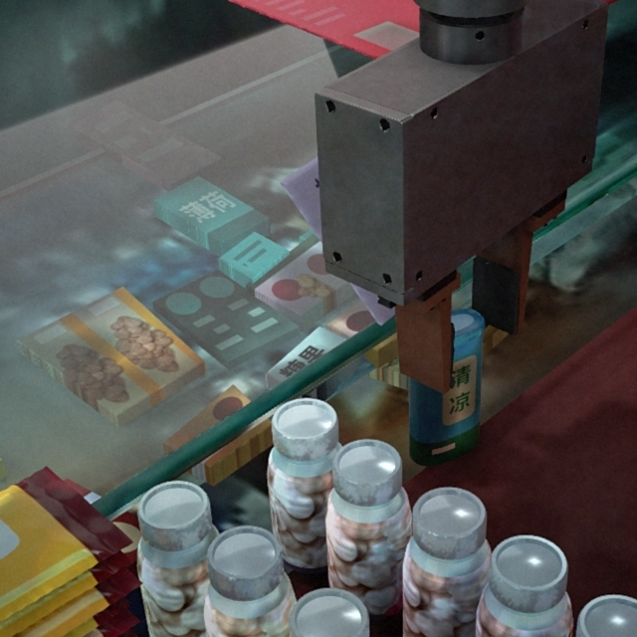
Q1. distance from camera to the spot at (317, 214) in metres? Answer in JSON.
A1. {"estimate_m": 0.566}

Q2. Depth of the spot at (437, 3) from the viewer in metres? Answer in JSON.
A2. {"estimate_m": 0.469}

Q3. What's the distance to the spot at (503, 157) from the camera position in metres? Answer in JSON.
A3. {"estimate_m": 0.507}

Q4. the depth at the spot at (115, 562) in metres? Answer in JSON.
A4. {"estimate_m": 0.422}

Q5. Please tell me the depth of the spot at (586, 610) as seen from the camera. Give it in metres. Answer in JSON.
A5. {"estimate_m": 0.434}

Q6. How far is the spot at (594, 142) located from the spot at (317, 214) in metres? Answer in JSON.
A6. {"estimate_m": 0.133}

